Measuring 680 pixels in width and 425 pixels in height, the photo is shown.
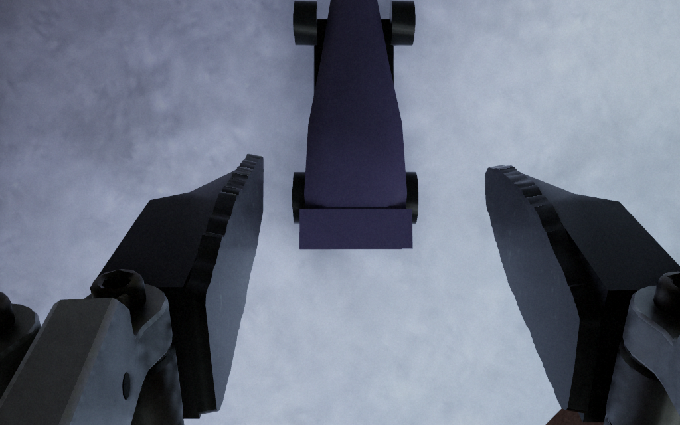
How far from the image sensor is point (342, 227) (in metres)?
0.162

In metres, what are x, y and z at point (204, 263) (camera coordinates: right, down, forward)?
(-0.017, 0.006, 0.083)

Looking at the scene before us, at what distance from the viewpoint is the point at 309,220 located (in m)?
0.162

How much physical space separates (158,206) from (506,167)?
0.063 metres

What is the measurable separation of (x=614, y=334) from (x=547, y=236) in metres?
0.017

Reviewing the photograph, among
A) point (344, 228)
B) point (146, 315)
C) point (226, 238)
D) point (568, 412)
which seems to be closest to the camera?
point (146, 315)

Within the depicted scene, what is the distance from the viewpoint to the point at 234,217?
98mm

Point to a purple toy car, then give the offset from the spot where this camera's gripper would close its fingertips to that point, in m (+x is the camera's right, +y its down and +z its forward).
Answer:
[347,145], offset (-0.005, -0.010, 0.029)

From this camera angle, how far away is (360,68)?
6.70 inches

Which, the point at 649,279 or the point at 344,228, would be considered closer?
the point at 649,279

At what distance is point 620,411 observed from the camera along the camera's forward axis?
0.246 feet

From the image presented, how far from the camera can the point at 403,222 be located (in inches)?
6.39

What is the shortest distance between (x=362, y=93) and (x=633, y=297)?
0.106 m

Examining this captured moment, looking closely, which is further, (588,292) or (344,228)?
(344,228)

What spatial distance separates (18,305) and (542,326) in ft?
0.224

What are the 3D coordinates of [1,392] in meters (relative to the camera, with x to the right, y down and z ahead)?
(-0.033, 0.018, 0.064)

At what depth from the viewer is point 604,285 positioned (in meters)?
0.078

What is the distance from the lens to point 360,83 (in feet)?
0.554
